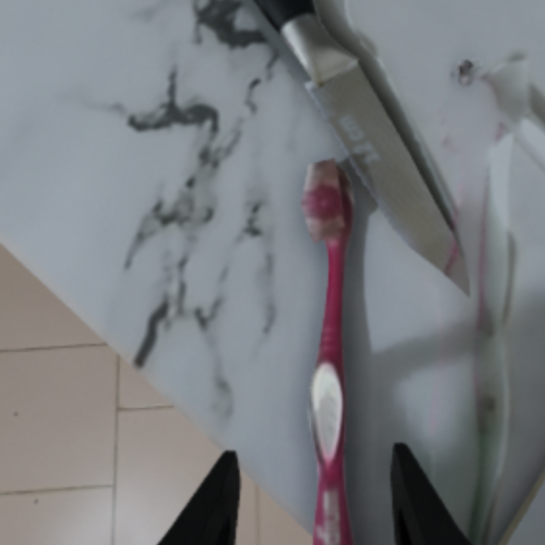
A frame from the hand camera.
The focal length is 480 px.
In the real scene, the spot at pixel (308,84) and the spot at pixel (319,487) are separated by 147 mm, point to point.
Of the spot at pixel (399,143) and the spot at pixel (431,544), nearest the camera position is the spot at pixel (431,544).
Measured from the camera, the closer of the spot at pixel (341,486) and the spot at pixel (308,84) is the spot at pixel (341,486).
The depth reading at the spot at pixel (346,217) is 170 mm.
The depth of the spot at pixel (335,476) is 145 mm.
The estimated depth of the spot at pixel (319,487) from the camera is 146 mm.
